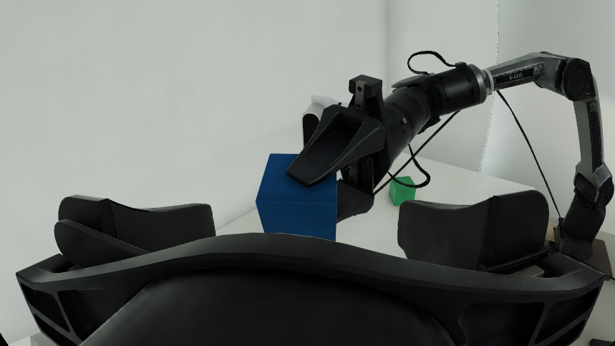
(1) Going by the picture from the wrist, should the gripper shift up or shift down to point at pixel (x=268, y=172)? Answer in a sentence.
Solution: Nudge it up.
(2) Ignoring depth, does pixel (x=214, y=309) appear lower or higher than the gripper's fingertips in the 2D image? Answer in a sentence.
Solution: Pixel (x=214, y=309) is lower in the 2D image.
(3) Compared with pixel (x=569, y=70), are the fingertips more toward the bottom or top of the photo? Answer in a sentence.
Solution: The fingertips are nearer the bottom of the photo than pixel (x=569, y=70).
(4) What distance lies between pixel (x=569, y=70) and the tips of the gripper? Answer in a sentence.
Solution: I'd put it at 384 mm.
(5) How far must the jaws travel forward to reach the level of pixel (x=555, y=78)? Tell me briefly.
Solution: 121 mm or so.
